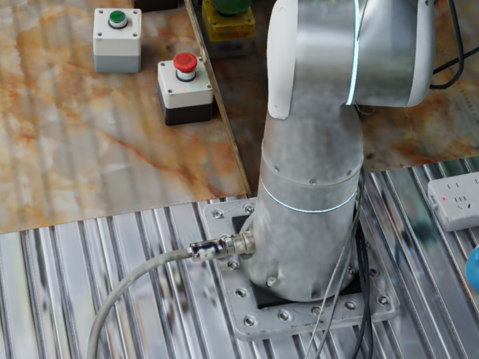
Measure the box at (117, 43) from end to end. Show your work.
Physical size ≈ 9.9 cm
Opposite edges: (117, 8), (117, 72)
Size in pixels = 72 - 8 = 64 px
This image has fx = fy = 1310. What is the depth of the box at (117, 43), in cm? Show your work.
Depth = focal length * physical size / size in pixels = 1310 * 9.9 / 64 = 202.6 cm
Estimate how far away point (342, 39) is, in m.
1.43
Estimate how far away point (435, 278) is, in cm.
174.8
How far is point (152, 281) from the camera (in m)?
1.74
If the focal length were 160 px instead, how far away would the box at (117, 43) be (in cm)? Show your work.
Depth = focal length * physical size / size in pixels = 160 * 9.9 / 64 = 24.8 cm
